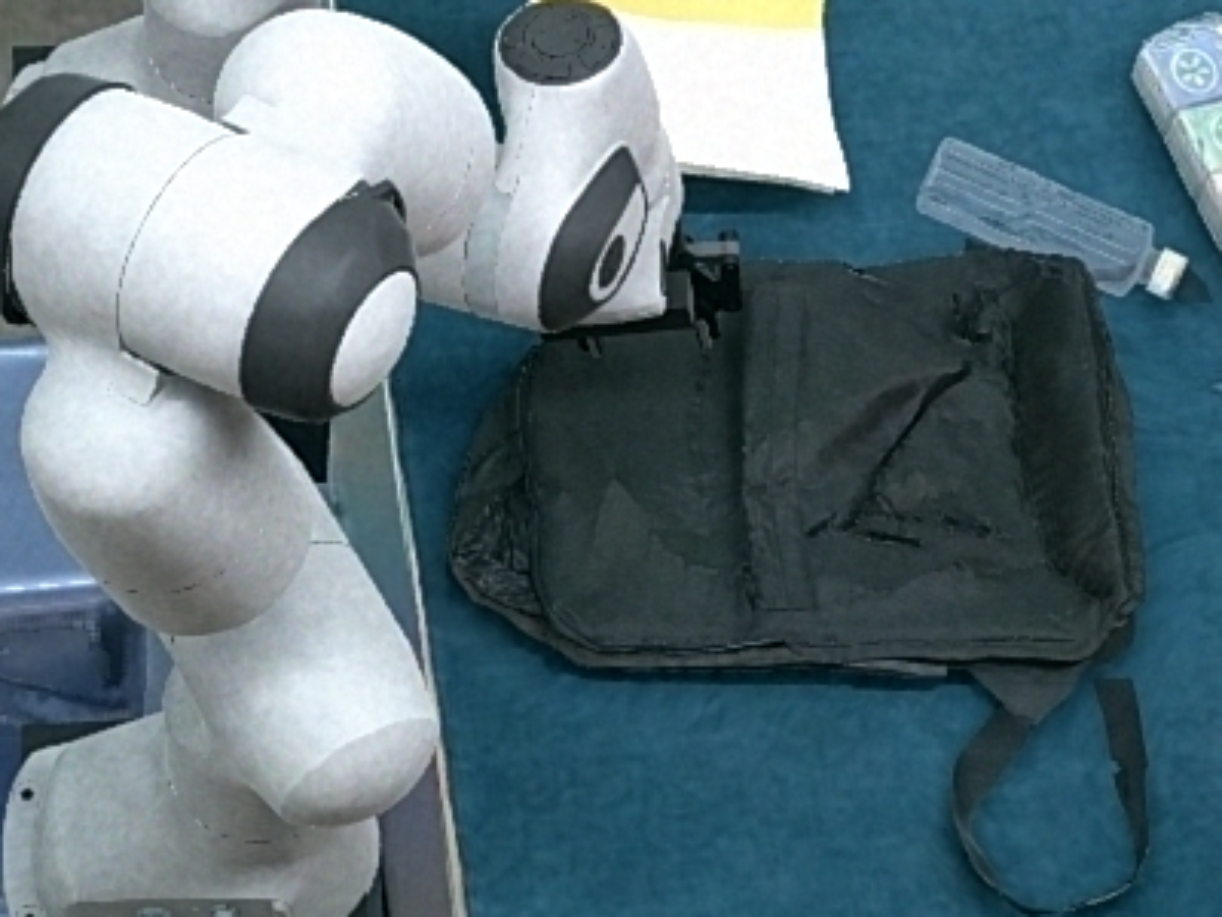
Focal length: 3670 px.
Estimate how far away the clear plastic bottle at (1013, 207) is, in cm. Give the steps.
Actual span ≈ 16.7 cm
Endpoints: (927, 171), (1154, 268)
Span in pixels = sqrt((1154 - 927)^2 + (268 - 171)^2) = 247 px
Depth = focal length * actual span / span in pixels = 3670 * 16.7 / 247 = 248.1 cm
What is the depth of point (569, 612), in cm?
229.1
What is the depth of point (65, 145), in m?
1.646
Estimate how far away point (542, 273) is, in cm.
200.1
